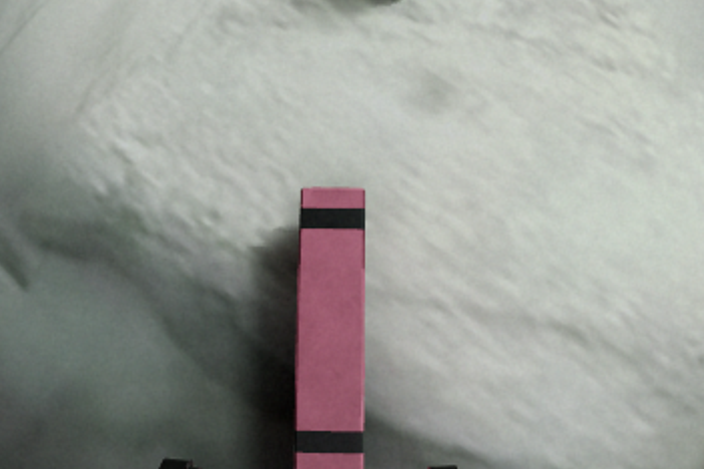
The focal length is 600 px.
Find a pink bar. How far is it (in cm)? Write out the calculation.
Location: (321, 397)
Opposite edges: (294, 418), (362, 419)
Size in the image = √((362 - 294)² + (419 - 418)²) = 68 px
Actual size ≈ 1.7 cm
Depth = focal length × actual size / size in the image = 600 × 1.7 / 68 = 15.0 cm
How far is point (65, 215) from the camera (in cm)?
19.7
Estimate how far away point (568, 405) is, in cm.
17.6
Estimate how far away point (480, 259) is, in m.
0.192
